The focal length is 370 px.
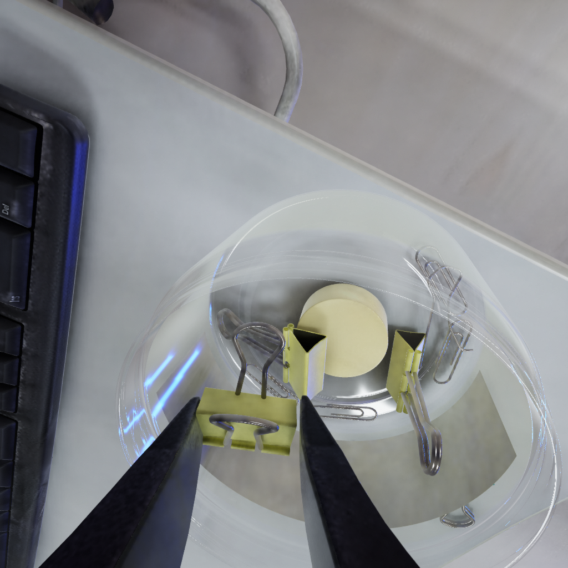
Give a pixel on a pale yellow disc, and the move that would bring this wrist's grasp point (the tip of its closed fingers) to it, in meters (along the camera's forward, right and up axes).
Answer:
(360,346), offset (0.023, 0.037, 0.015)

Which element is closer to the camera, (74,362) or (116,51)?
(116,51)

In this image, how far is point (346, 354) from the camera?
0.130 m

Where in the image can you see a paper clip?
[350, 406]

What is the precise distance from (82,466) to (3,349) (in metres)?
0.101

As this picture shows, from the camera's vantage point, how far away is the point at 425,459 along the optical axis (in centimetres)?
10.7

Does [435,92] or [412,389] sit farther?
[435,92]

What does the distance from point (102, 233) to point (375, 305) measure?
4.40 inches

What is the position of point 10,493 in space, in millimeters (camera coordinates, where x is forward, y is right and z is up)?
(213, -157, -121)

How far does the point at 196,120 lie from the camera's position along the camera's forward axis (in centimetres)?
12.5

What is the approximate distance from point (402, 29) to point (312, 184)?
8.5cm

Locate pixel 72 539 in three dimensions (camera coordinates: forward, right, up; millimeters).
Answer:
(62, -36, -43)

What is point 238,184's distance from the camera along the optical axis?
0.131 meters

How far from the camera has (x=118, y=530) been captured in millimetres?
64

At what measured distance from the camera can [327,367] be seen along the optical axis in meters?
0.134

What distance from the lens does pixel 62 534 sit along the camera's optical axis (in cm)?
25.6

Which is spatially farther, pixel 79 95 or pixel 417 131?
pixel 417 131

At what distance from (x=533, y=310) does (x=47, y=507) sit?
0.998 feet

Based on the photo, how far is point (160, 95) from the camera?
124 mm

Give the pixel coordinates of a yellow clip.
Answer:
(221, 416)
